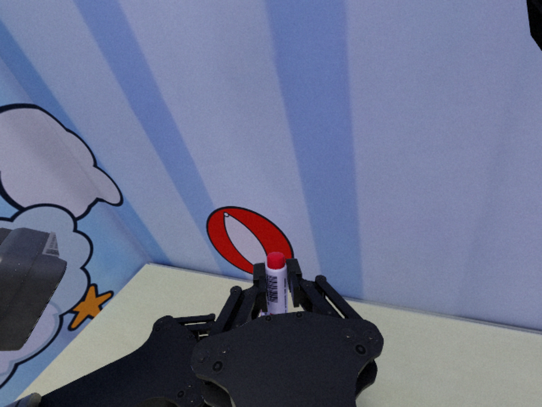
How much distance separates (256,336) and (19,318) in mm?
100

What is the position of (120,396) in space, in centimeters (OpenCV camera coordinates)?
(-10.0, 12.8, 14.7)

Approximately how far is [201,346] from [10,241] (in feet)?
0.316

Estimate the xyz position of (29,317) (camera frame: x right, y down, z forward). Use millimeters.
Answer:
(-102, 48, 93)

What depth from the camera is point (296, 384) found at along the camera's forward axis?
0.293 ft

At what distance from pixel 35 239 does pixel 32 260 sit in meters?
0.020

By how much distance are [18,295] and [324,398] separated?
12.8 cm

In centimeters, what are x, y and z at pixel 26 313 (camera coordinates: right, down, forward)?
(-10.2, 4.6, 9.2)

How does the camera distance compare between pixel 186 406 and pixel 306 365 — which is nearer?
pixel 306 365

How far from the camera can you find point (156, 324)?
0.664 ft

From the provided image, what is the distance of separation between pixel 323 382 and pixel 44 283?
0.123 m

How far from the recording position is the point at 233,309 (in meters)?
0.130

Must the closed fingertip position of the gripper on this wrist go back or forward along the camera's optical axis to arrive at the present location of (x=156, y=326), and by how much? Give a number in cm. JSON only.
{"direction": "forward", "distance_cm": 2.7}

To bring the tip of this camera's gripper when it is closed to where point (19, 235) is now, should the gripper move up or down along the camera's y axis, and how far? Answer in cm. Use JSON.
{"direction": "up", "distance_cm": 3.4}

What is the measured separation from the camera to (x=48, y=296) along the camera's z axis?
95 millimetres

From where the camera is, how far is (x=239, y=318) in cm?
12.3

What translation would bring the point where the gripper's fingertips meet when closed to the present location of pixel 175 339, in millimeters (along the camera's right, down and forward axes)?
(-85, 67, 15)

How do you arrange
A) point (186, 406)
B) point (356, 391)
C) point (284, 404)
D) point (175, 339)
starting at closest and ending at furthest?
point (284, 404)
point (356, 391)
point (186, 406)
point (175, 339)

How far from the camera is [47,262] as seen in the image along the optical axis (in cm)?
9.5

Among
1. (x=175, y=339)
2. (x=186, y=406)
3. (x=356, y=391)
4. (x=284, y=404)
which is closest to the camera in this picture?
(x=284, y=404)

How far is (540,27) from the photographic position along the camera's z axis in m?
0.011

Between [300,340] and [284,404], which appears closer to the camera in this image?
[284,404]

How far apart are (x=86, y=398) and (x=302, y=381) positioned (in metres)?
0.154

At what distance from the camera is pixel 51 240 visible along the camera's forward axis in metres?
0.111

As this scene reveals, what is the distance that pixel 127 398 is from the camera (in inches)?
5.74

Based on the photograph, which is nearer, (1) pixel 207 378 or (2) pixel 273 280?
(1) pixel 207 378

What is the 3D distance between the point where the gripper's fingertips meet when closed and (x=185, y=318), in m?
0.114
